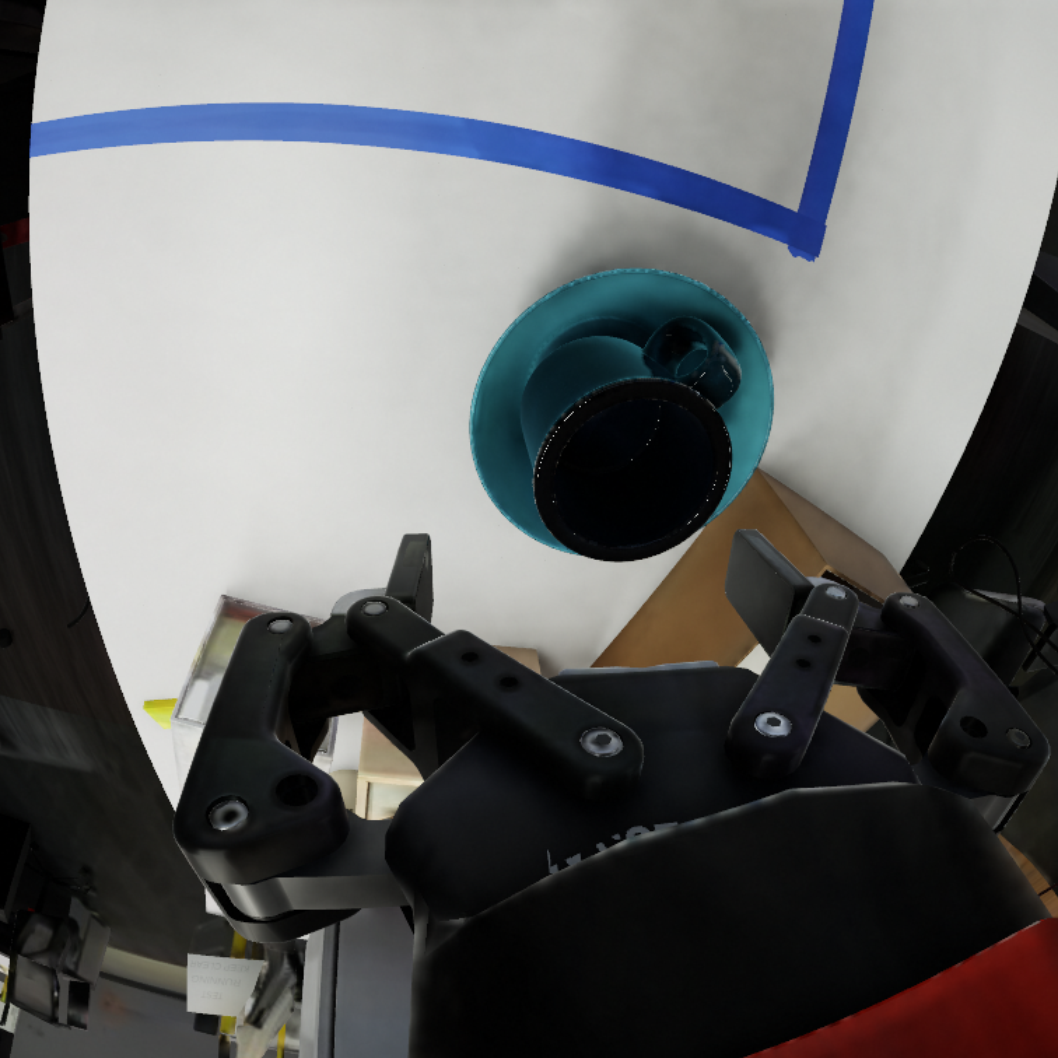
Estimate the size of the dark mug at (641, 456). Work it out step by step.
Physical size ~ 12.2 cm
Edges: (618, 338), (661, 553)
Size in pixels = sqrt((661 - 618)**2 + (553 - 338)**2) = 219 px
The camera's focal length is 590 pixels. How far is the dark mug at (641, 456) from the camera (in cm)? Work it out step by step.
Distance = focal length * physical size / size in pixels = 590 * 12.2 / 219 = 32.9 cm
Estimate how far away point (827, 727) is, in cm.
8.1
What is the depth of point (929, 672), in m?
0.09
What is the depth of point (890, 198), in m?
0.29
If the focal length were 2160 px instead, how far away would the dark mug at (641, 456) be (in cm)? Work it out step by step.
Distance = focal length * physical size / size in pixels = 2160 * 12.2 / 219 = 120.3 cm
